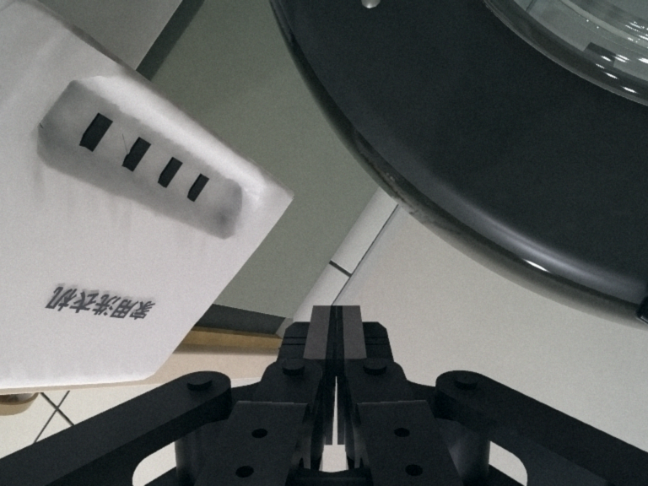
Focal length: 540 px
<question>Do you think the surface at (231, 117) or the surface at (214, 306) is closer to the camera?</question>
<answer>The surface at (231, 117).</answer>
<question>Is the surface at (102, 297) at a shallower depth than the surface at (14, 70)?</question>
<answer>No.</answer>
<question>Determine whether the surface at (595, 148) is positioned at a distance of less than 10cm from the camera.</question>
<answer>No.</answer>
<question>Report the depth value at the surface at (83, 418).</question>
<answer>87.7cm.</answer>
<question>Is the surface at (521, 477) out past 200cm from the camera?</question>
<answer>No.</answer>
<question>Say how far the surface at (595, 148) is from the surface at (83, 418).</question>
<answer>88.8cm.</answer>
